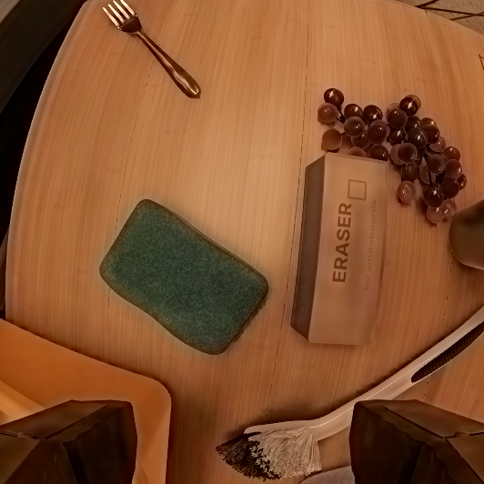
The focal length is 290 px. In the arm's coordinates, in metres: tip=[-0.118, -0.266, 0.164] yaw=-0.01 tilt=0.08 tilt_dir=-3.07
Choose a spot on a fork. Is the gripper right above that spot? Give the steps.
Fork: pixel (168, 63)
Where the gripper would land: (256, 321)
Error right in the picture ≈ -0.079 m
Error up in the picture ≈ 0.227 m
Picture right, in the arm's axes = (cos(yaw), sin(yaw)) = (cos(-0.01), sin(-0.01)) = (1.000, -0.010)
Picture up, in the arm's axes = (-sin(yaw), cos(yaw)) = (0.010, 1.000)
Move = error right × picture right + error up × picture up = -0.079 × (1.000, -0.010) + 0.227 × (0.010, 1.000) = (-0.077, 0.228) m
New position = tip + move = (-0.118, -0.266) + (-0.077, 0.228) = (-0.195, -0.038) m
Length of the move = √((-0.077)² + 0.228²) = 0.241 m
Lined up (within 0.02 m)? 0.241 ≥ 0.02, so no
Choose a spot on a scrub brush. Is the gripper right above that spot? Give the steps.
Scrub brush: pixel (253, 448)
Where the gripper would land: (256, 321)
Error right in the picture ≈ 0.000 m
Error up in the picture ≈ -0.089 m
Picture right, in the arm's axes = (cos(yaw), sin(yaw)) = (cos(-0.01), sin(-0.01)) = (1.000, -0.010)
Picture up, in the arm's axes = (-sin(yaw), cos(yaw)) = (0.010, 1.000)
Move = error right × picture right + error up × picture up = 0.000 × (1.000, -0.010) + (-0.089) × (0.010, 1.000) = (-0.001, -0.089) m
New position = tip + move = (-0.118, -0.266) + (-0.001, -0.089) = (-0.119, -0.355) m
Length of the move = √((-0.001)² + (-0.089)²) = 0.089 m
Lined up (within 0.02 m)? 0.089 ≥ 0.02, so no
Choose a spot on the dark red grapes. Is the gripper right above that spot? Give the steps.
Dark red grapes: pixel (438, 206)
Where the gripper would land: (256, 321)
Error right in the picture ≈ 0.149 m
Error up in the picture ≈ 0.088 m
Picture right, in the arm's axes = (cos(yaw), sin(yaw)) = (cos(-0.01), sin(-0.01)) = (1.000, -0.010)
Picture up, in the arm's axes = (-sin(yaw), cos(yaw)) = (0.010, 1.000)
Move = error right × picture right + error up × picture up = 0.149 × (1.000, -0.010) + 0.088 × (0.010, 1.000) = (0.150, 0.087) m
New position = tip + move = (-0.118, -0.266) + (0.150, 0.087) = (0.032, -0.179) m
Length of the move = √(0.150² + 0.087²) = 0.173 m
Lined up (within 0.02 m)? 0.173 ≥ 0.02, so no
